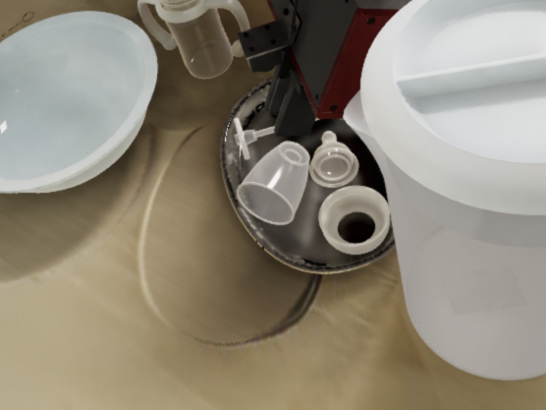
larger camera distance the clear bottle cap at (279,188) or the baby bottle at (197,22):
the baby bottle
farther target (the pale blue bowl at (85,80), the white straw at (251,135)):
the pale blue bowl
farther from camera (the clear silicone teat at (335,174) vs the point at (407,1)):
the clear silicone teat at (335,174)
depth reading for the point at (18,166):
590 millimeters
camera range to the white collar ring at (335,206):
504 millimeters
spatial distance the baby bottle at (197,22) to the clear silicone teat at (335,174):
176 millimeters
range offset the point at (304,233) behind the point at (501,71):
227 millimeters
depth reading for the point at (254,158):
553 millimeters
